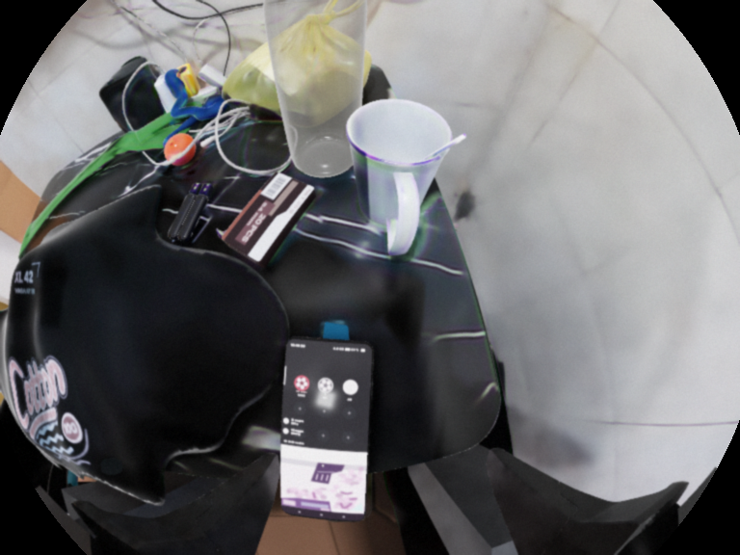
> how far do I still have to push forward to be even with point (212, 360)
Use mm.
~113 millimetres
> Relative to the gripper, how far over to the left or right is the grey lighter seen at (199, 202) (mm)?
200 millimetres to the left
> What vertical jog, in the gripper's own frame, puts the fingertips in line with the white mug (mm)?
141 millimetres up
> Looking down the gripper's axis, how far ahead of the tips is the dark grey lighter seen at (184, 212) (mm)?
~181 millimetres
> Where does the small brown box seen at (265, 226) sit laterally compared with the fingertips (mm)?
105 millimetres to the left
> Robot self-check: advance 460 millimetres in gripper direction; still short of the grey lighter seen at (199, 202)?
nope
> How far would the fingers have to move in a straight line to touch the black cloth garment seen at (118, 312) (mm)?
~281 millimetres
